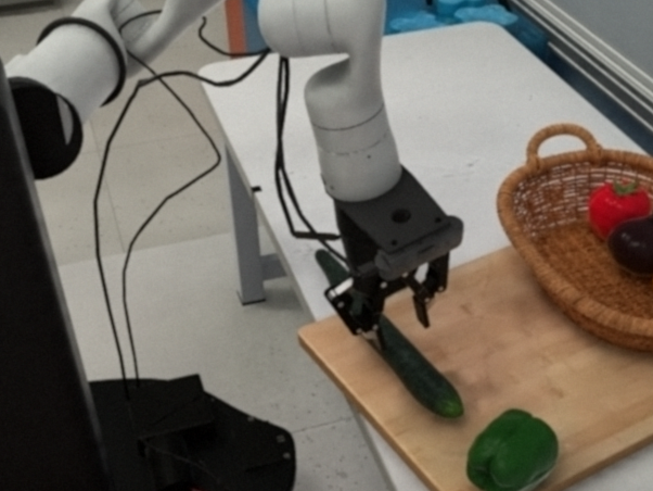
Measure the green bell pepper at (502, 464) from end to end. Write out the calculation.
Physical size ≈ 9.2 cm
Endpoints: (479, 488), (545, 422)
Size in pixels = sqrt((545 - 479)^2 + (488 - 422)^2) = 93 px
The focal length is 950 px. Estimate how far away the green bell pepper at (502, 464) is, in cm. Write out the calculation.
Depth = focal length * physical size / size in pixels = 950 * 9.2 / 93 = 94.0 cm
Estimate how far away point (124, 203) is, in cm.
239.1
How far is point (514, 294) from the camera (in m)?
1.208
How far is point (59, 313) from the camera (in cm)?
97.2
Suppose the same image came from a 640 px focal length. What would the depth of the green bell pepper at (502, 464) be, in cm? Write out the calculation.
Depth = focal length * physical size / size in pixels = 640 * 9.2 / 93 = 63.3 cm
